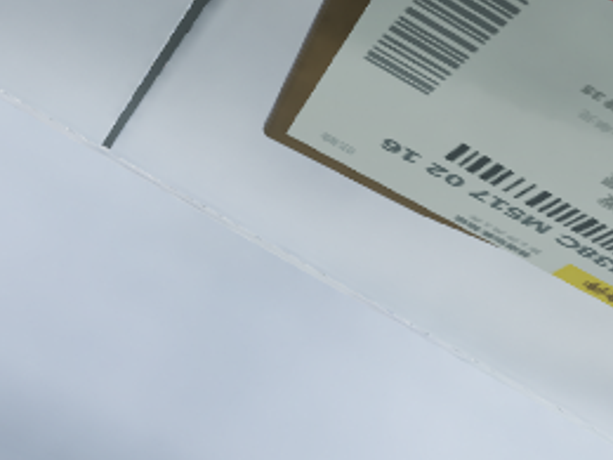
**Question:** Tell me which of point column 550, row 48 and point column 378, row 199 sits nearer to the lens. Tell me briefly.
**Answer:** point column 550, row 48

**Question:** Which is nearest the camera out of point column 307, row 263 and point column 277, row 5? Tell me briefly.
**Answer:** The closer one is point column 277, row 5.

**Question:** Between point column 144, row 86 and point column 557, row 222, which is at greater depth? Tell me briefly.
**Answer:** Point column 144, row 86 is farther.

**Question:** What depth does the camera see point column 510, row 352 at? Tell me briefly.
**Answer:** It's roughly 553 mm from the lens.

